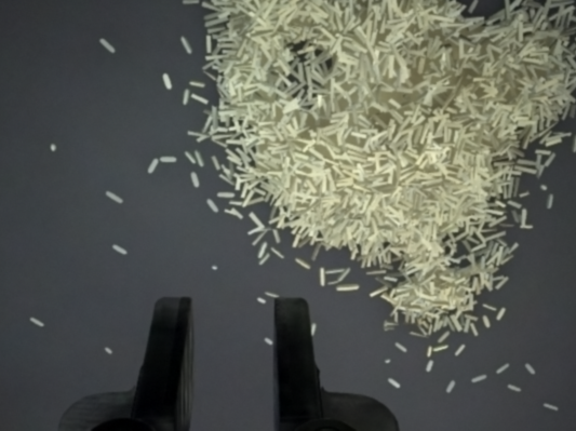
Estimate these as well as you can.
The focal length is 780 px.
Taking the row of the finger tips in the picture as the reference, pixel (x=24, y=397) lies below it.
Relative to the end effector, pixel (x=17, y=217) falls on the left.
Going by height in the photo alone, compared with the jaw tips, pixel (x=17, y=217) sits higher.
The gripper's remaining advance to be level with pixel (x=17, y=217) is 0.140 m.
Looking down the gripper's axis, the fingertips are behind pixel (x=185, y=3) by 0.140 m.
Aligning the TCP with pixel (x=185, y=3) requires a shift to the left.
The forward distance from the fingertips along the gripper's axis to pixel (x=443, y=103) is 0.136 m.
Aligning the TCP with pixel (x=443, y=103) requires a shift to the right.
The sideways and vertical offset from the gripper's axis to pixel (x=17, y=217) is 0.087 m to the left and 0.042 m down.
